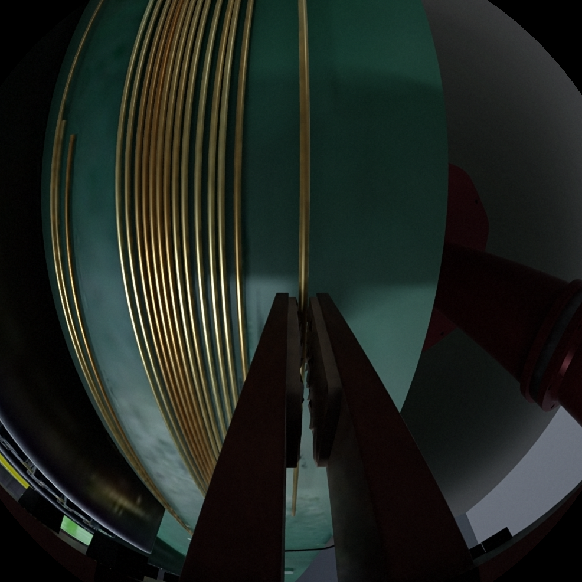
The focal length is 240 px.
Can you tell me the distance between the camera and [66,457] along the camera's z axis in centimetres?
7.4

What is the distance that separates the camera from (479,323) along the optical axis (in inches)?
9.21

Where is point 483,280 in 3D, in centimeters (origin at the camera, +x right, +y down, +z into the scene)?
(24.0, -1.4, 23.9)

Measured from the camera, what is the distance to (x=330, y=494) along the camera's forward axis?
0.032m

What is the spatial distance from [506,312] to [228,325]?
0.897 ft

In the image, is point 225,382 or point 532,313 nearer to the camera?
point 225,382

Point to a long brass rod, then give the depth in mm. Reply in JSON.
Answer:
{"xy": [77, 333], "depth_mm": 92}

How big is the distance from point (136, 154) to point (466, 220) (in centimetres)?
73.9

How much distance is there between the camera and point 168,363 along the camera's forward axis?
95 millimetres

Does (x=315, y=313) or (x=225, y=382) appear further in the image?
(x=225, y=382)

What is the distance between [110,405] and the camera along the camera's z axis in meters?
0.107

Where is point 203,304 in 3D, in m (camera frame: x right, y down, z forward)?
(-0.032, 0.005, 0.085)

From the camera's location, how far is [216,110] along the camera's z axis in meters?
0.064

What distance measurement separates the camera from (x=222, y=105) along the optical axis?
2.47 inches

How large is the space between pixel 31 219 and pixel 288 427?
14.2 centimetres

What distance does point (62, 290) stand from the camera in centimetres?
8.3

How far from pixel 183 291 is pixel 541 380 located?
28.3 cm
